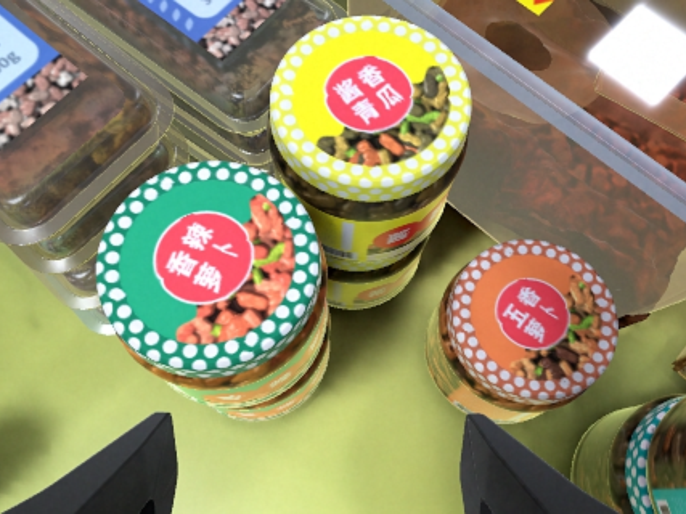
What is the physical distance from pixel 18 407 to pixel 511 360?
336 millimetres

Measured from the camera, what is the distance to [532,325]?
0.374m

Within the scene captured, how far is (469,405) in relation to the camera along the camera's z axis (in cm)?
42.1

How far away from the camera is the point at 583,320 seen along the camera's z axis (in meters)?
0.376

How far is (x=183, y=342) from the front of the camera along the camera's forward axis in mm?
263

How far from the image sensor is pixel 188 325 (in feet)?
0.872

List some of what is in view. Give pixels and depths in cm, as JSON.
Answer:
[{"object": "green lidded jar", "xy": [291, 363], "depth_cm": 30.4}, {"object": "orange lidded jar", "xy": [492, 407], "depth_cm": 39.7}, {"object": "yellow lidded jar", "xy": [386, 135], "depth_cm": 30.0}]

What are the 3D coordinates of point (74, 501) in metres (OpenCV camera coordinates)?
(-0.031, 0.029, 0.075)

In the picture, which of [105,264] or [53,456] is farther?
[53,456]

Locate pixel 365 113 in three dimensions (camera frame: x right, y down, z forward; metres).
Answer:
(0.011, -0.068, 0.304)

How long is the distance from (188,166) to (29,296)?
25.7cm

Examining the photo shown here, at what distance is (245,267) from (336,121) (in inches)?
3.26

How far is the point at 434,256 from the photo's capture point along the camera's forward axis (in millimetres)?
495

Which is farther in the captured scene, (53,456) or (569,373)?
(53,456)

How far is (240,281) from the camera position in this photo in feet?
0.896

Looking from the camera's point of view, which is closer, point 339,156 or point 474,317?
point 339,156

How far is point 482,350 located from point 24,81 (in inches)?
10.70

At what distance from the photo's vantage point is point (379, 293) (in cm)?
44.5
